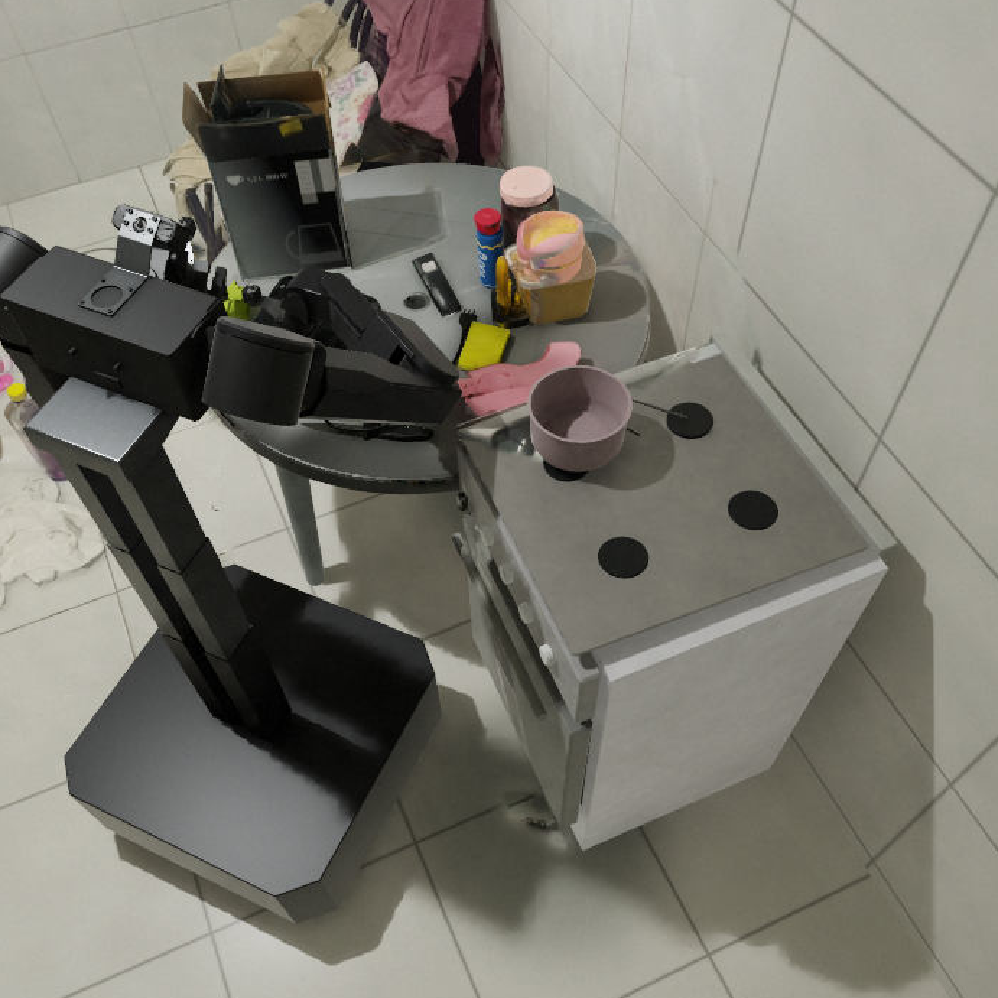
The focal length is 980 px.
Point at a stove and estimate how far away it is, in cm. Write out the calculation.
Location: (682, 533)
Edge pixels: (530, 633), (872, 512)
Size in pixels = sqrt((872 - 530)^2 + (633 - 512)^2) = 363 px
Physical size: about 55.4 cm
Distance from the camera = focal length * physical size / size in pixels = 980 * 55.4 / 363 = 149.6 cm
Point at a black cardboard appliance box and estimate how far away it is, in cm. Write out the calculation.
Location: (293, 218)
Edge pixels: (213, 183), (337, 167)
Size in pixels = sqrt((337 - 213)^2 + (183 - 167)^2) = 125 px
Physical size: about 23.4 cm
Distance from the camera = focal length * physical size / size in pixels = 980 * 23.4 / 125 = 183.5 cm
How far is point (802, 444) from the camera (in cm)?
156.6
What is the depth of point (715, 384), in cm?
164.1
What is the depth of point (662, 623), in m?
1.40
